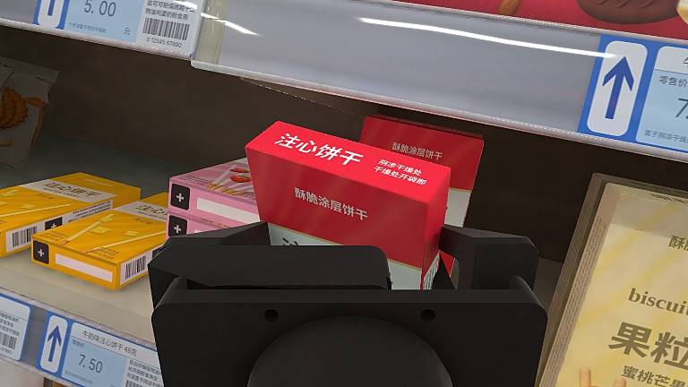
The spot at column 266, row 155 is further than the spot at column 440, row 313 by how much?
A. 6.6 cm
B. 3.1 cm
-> A
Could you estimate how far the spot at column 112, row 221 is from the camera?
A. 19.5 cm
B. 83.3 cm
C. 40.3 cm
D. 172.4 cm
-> C
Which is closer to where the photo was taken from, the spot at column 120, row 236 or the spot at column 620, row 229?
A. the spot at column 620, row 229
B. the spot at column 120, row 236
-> A
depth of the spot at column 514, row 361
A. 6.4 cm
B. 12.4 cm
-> B
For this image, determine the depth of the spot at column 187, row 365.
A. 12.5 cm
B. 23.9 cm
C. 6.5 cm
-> A
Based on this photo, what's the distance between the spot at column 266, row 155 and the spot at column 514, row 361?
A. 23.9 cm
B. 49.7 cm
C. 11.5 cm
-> C
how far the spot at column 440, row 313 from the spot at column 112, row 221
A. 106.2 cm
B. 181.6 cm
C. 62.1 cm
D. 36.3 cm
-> D
